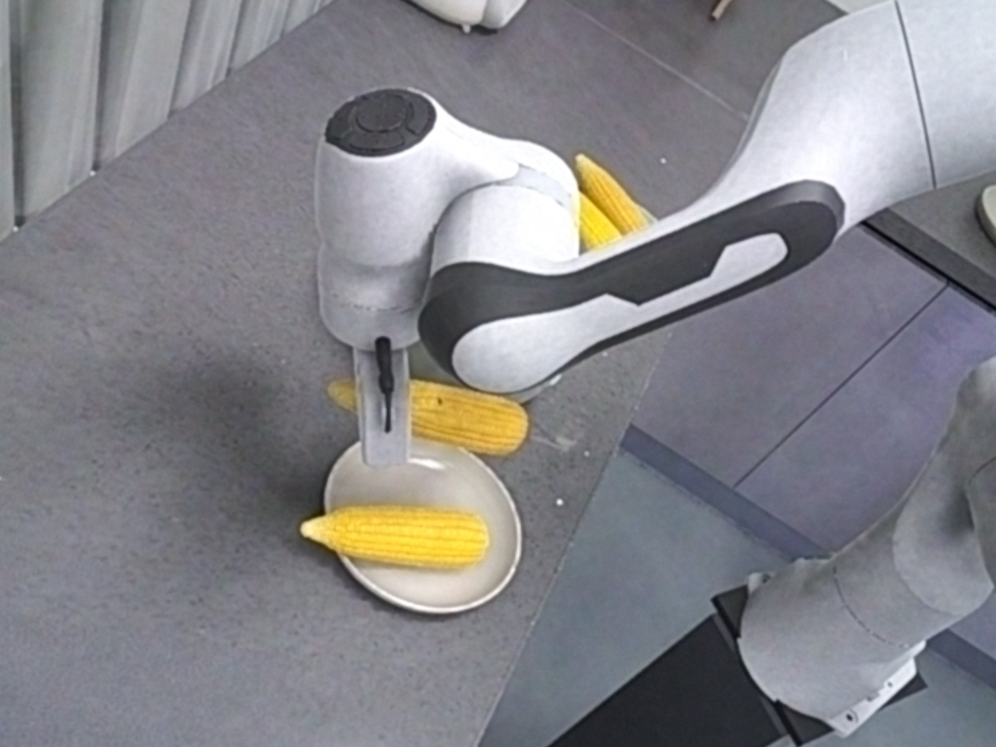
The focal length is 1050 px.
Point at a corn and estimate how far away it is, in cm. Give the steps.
Position in the image: (493, 414)
Endpoints: (459, 447), (471, 391)
Size in pixels = √((471 − 459)² + (447 − 391)²) = 57 px
Physical size ≈ 5.0 cm
Depth = focal length × physical size ÷ size in pixels = 1050 × 5.0 ÷ 57 = 92.1 cm
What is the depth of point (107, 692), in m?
0.831
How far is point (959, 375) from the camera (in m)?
1.879
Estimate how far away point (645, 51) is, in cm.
172.9
